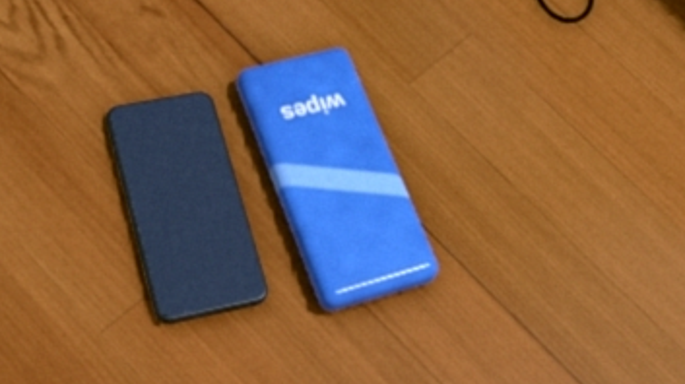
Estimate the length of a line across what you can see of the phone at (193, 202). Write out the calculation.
True size: about 7.0 cm
Edges: (130, 219), (240, 191)
Size in pixels = sqrt((240 - 130)^2 + (219 - 191)^2) = 114 px
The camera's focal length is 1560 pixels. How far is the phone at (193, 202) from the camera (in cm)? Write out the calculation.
Depth = focal length * true size / size in pixels = 1560 * 7.0 / 114 = 95.8 cm
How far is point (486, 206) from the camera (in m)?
1.01
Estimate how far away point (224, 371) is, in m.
0.92
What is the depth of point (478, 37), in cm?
107.7
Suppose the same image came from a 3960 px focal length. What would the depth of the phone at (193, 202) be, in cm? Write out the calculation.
Depth = focal length * true size / size in pixels = 3960 * 7.0 / 114 = 243.2 cm
